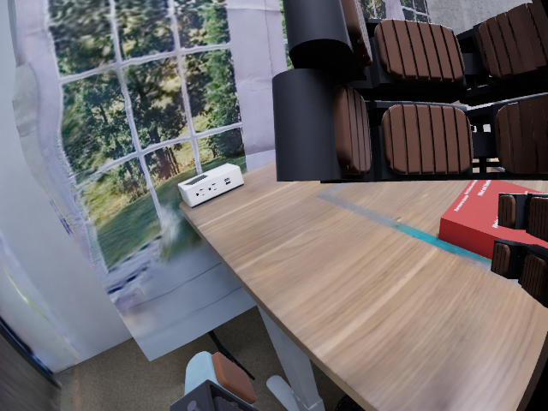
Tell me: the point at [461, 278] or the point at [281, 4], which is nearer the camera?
The point at [461, 278].
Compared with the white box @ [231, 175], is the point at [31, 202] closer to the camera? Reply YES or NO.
NO.
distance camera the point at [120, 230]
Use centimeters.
Around 55.9 cm.
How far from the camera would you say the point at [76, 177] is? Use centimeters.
Around 47.5 cm.
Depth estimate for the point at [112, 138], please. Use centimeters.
Around 49.0 cm.
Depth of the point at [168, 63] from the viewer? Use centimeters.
Around 50.4 cm.
